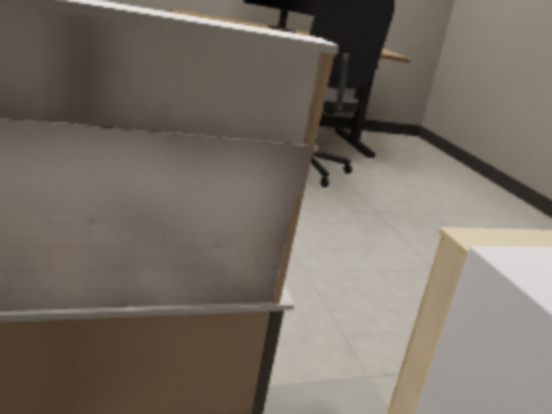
distance between point (328,233) and point (79,68) (millimetres) = 1872
point (328,233) range from camera (millimetres) = 2463
farther from viewpoint point (83,298) vs point (79,68) = point (83,298)
depth at point (245,257) (millimetres) = 859
